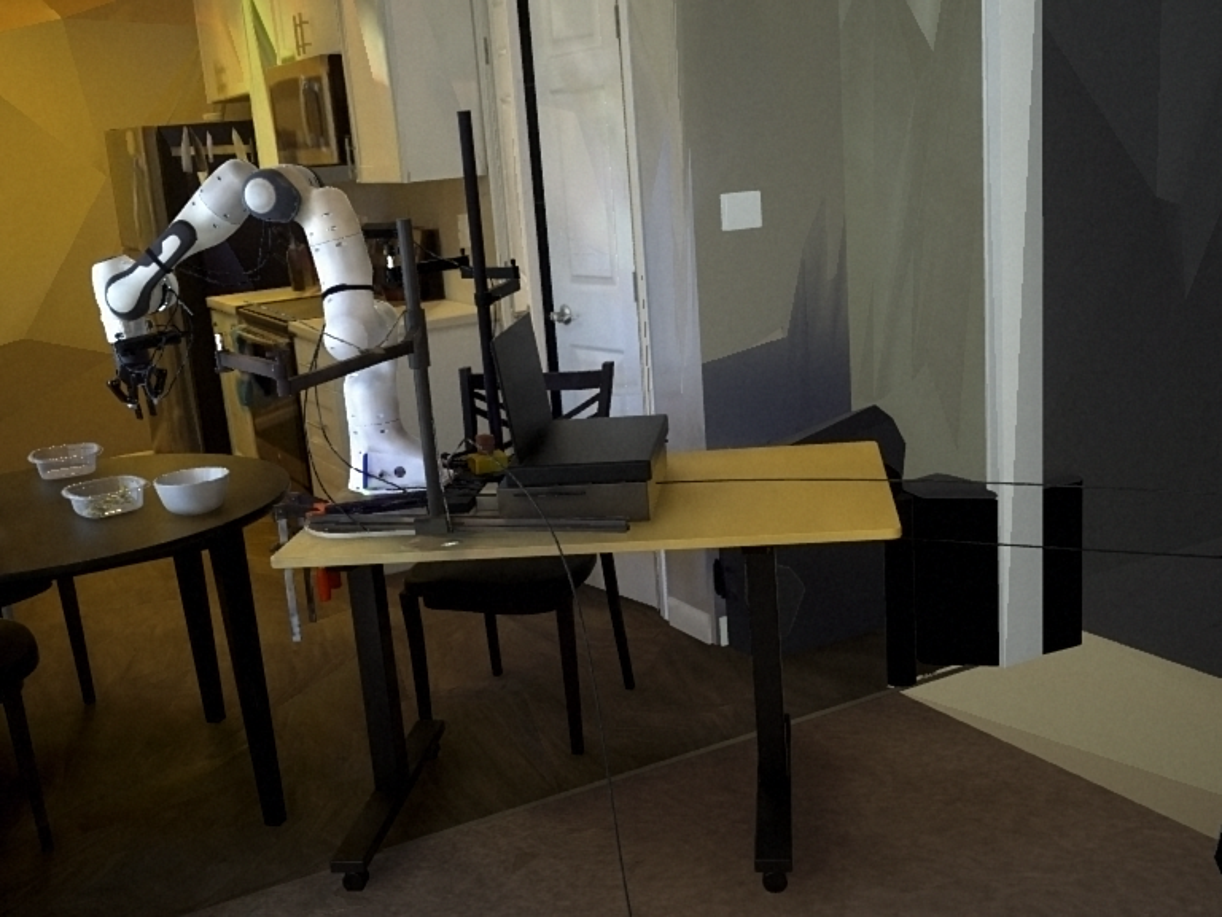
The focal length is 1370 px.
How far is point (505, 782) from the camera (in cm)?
327.5
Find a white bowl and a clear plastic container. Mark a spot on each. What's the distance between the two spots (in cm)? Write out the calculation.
White bowl: at (188, 495), depth ~ 293.7 cm
Clear plastic container: at (101, 494), depth ~ 314.2 cm
Gap across the image ~ 26.3 cm
Depth gap = 314.2 - 293.7 = 20.5 cm
Distance = sqrt(gap across the image**2 + depth gap**2) = sqrt(26.3**2 + 20.5**2) = 33.3 cm
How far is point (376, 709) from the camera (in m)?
3.04
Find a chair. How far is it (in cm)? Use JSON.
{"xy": [471, 586], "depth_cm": 334.8}
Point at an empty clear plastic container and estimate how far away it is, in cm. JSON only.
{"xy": [73, 462], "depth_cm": 345.0}
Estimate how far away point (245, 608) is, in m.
3.02
